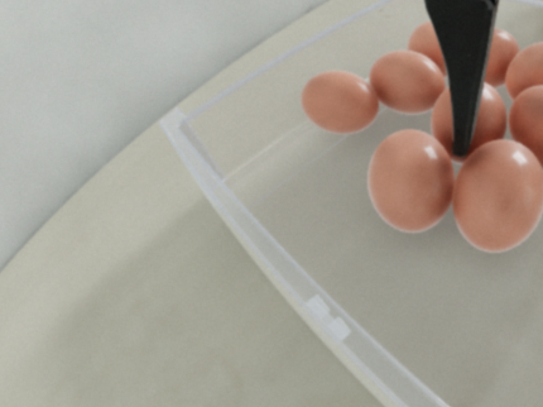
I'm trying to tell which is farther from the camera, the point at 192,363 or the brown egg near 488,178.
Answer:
The point at 192,363
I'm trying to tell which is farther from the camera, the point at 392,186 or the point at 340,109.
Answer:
The point at 340,109
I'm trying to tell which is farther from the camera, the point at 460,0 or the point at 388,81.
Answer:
The point at 388,81
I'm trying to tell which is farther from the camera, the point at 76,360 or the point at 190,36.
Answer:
The point at 190,36
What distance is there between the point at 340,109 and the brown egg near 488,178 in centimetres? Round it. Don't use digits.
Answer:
Eleven centimetres
